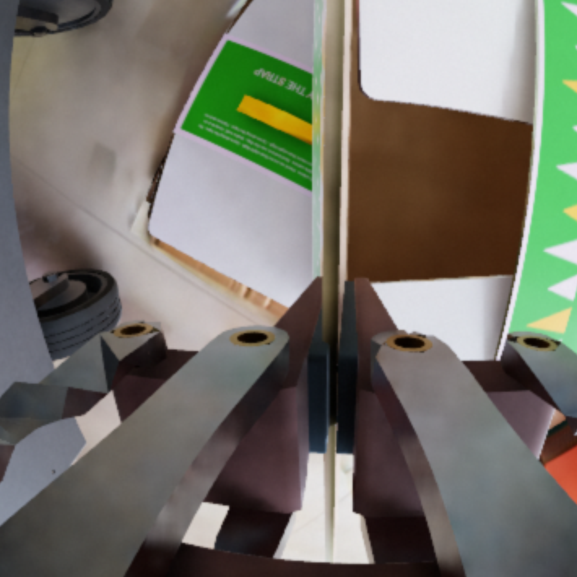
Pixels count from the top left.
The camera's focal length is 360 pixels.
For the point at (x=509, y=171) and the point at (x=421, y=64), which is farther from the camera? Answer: The point at (x=509, y=171)
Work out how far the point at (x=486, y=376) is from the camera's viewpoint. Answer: 4.1 cm
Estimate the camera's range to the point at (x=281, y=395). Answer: 4.2 cm
